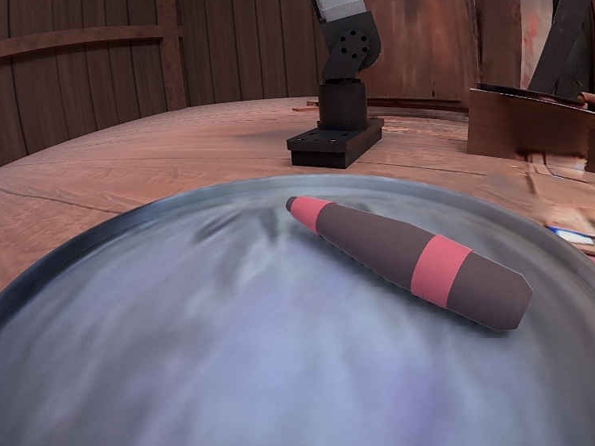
Operator: The screwdriver handle located at (456, 276) is how far from the camera?
Robot: 10.5 cm.
Operator: What's the depth of the spot at pixel (519, 18) in this frame?
Robot: 57.0 cm.
Operator: quick check: the spot at pixel (318, 126) or the spot at pixel (357, 295) closer to cam?
Robot: The spot at pixel (357, 295).
